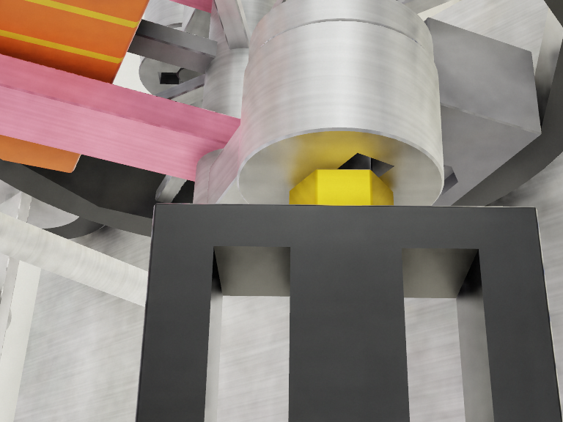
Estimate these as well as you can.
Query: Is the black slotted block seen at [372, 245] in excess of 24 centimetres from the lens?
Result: no
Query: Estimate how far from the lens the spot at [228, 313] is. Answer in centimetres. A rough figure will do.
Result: The spot at [228, 313] sits about 27 centimetres away.
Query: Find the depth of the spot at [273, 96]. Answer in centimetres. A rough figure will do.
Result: It's about 11 centimetres away.
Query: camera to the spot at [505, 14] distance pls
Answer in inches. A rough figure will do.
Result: About 9 inches.
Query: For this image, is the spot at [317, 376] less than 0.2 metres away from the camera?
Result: yes
